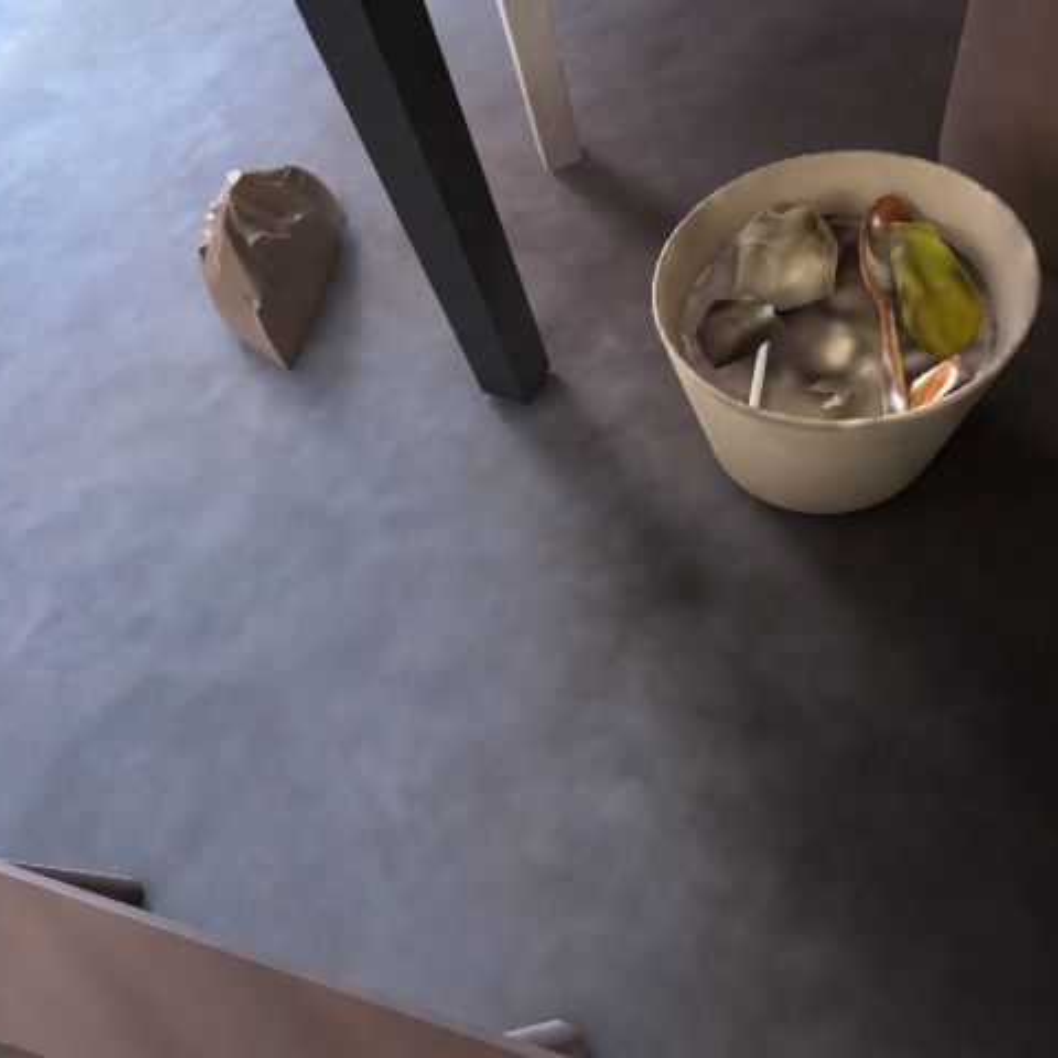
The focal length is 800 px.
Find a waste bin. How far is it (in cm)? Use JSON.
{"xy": [988, 228], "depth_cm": 47.2}
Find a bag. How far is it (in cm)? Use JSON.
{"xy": [243, 267], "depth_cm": 68.2}
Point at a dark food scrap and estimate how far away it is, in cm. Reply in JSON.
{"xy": [737, 318], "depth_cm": 49.4}
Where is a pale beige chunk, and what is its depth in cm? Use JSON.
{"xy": [796, 256], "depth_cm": 49.1}
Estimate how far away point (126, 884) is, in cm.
50.2
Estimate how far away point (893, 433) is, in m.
0.422
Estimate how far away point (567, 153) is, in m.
0.760
